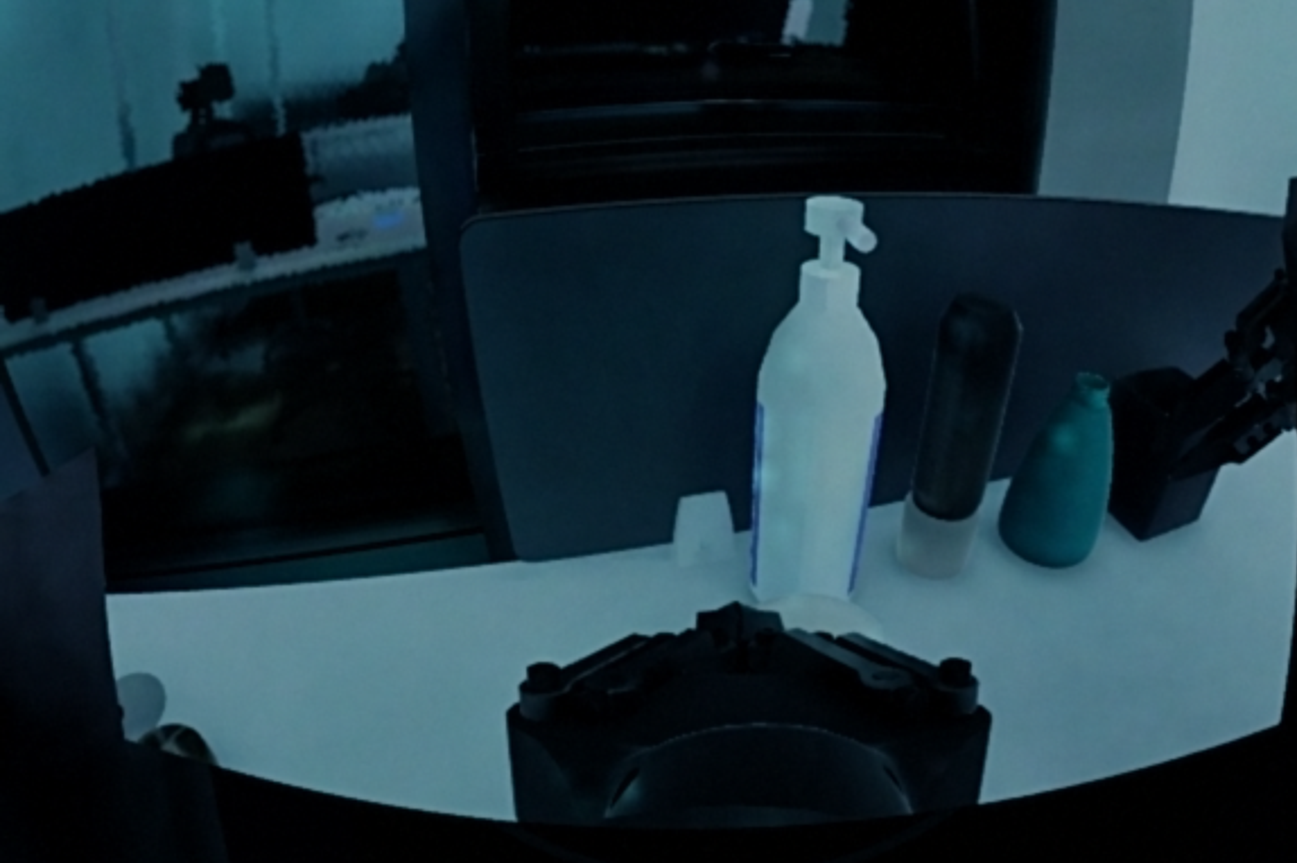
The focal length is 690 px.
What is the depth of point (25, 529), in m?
0.010
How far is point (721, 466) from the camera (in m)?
0.454
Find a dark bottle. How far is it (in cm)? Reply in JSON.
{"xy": [965, 407], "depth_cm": 39.6}
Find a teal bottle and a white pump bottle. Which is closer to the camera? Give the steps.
Teal bottle: pixel (1069, 511), depth ≈ 44.0 cm
White pump bottle: pixel (814, 522), depth ≈ 38.8 cm
Comparison: 38.8 < 44.0
Closer: white pump bottle
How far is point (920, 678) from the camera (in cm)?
12.2
